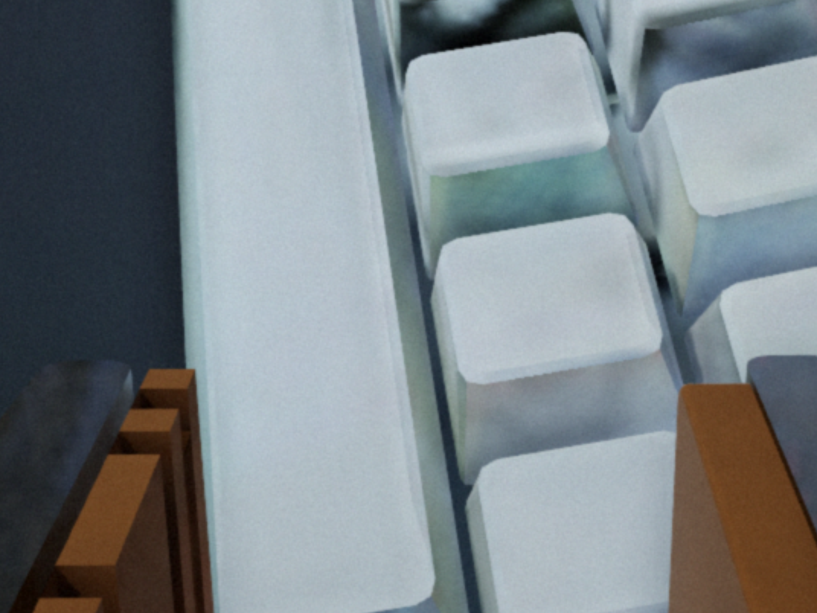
Input: Please tell me how far I should go up or down in the tool frame to center on the spot at pixel x=736, y=141. Give it in cm.
Output: 0.5 up
Input: What move do the gripper fingers need, in their own frame, to reach the spot at pixel x=246, y=128 (cm)?
Output: 1.7 left / 0.3 up / 5.7 forward
Input: How far from the tips of my gripper is the spot at pixel x=390, y=287 (cm)?
Output: 4.4
Input: State whether the spot at pixel x=736, y=141 appears left or right of the gripper.
Output: right
Input: Give me the depth of the spot at pixel x=736, y=141. Give it in cm.
Output: 11.0
